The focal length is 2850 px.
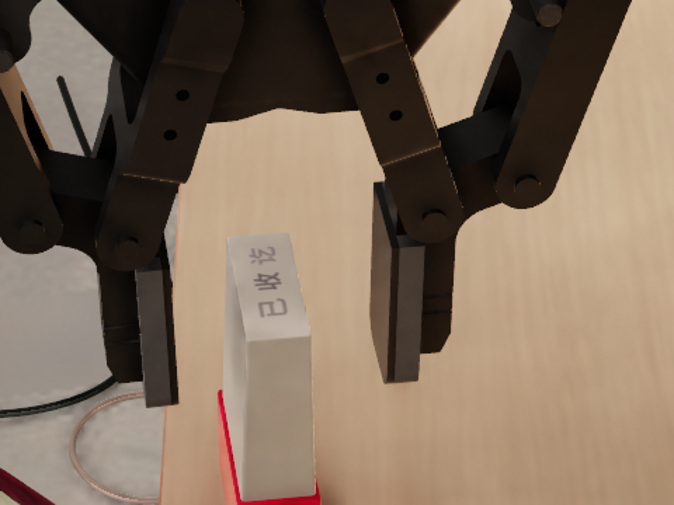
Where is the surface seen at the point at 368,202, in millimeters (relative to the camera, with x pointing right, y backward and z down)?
(8, -702, -12)

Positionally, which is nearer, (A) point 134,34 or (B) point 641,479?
(A) point 134,34

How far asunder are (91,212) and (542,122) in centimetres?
8.7

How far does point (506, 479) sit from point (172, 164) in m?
0.136

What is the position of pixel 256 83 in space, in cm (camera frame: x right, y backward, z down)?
(-1.5, -52.6, -3.1)

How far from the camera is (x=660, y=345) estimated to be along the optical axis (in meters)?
0.661

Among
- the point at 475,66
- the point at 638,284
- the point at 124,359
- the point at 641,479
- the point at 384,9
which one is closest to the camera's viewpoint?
the point at 384,9

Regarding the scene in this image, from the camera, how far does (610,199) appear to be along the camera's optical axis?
705mm

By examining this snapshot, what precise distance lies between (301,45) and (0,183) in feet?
0.203

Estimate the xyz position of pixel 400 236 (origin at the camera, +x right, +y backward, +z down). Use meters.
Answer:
(0.013, -0.557, -0.003)

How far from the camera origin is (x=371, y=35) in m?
0.513

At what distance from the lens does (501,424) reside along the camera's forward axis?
63.9cm

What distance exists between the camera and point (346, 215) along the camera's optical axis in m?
0.698

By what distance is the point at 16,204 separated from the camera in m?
0.533

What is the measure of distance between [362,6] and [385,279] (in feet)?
0.249

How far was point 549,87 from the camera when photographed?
53.5cm

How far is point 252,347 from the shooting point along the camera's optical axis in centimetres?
56.1

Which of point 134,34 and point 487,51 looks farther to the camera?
point 487,51

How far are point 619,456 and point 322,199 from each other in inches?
4.49

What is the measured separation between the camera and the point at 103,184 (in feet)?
1.793

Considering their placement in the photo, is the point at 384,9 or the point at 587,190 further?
the point at 587,190

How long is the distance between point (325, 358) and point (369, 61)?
0.149 meters

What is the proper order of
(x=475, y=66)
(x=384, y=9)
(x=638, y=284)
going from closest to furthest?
(x=384, y=9) < (x=638, y=284) < (x=475, y=66)
